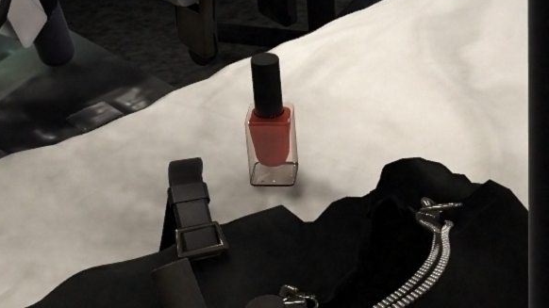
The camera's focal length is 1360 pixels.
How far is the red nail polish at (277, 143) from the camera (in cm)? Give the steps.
True span ≈ 3.0 cm
Endpoints: (247, 146), (296, 142)
Apparent span = sqrt((296 - 247)^2 + (146 - 142)^2) = 49 px
Depth = focal length * true span / apparent span = 1360 * 3.0 / 49 = 83.3 cm
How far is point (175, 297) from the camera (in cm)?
55.8
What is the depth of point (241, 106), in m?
0.91
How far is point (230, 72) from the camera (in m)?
0.96
